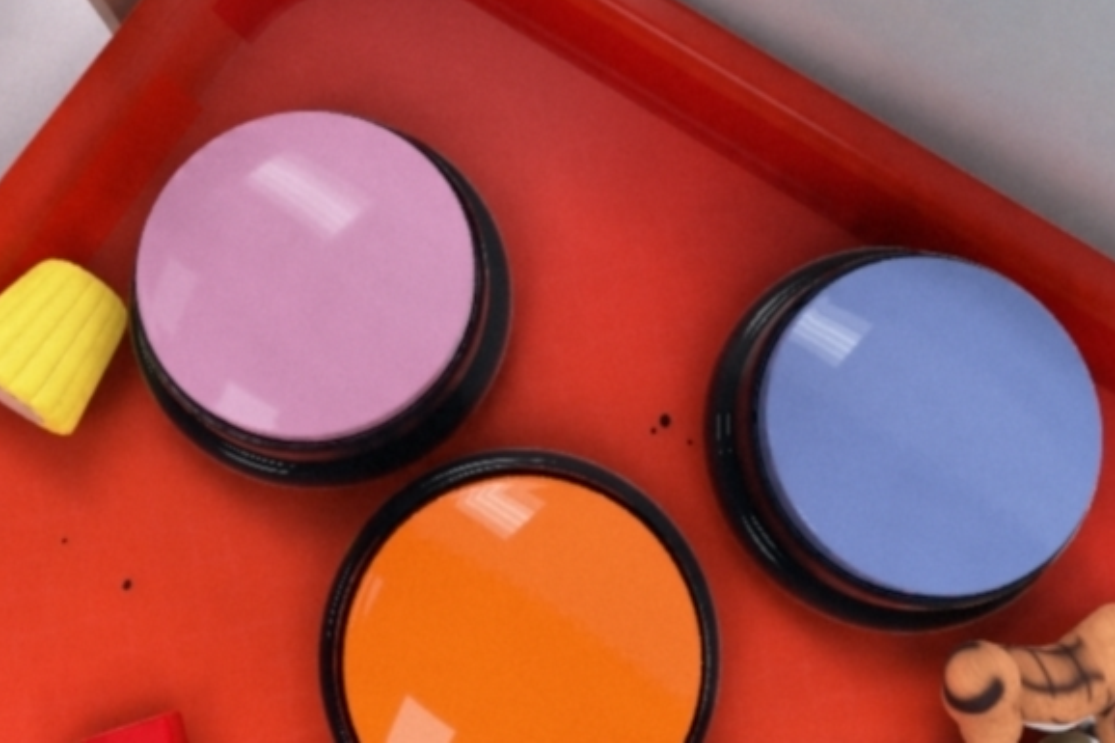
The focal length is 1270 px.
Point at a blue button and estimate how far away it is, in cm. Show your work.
Pixel: (867, 406)
Opposite edges: (758, 296), (1039, 577)
Size in the image = √((1039 − 758)² + (577 − 296)²) = 397 px
Actual size ≈ 8.3 cm
Distance = focal length × actual size ÷ size in the image = 1270 × 8.3 ÷ 397 = 26.6 cm
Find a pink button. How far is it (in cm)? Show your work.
Pixel: (340, 367)
Opposite edges: (129, 300), (513, 300)
Size in the image = 513 − 129 = 384 px
Actual size ≈ 8.3 cm
Distance = focal length × actual size ÷ size in the image = 1270 × 8.3 ÷ 384 = 27.5 cm
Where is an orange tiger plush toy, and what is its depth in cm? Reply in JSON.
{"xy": [1088, 687], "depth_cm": 26.4}
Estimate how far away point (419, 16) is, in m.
0.32
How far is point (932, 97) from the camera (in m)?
0.29
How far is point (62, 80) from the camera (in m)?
0.33
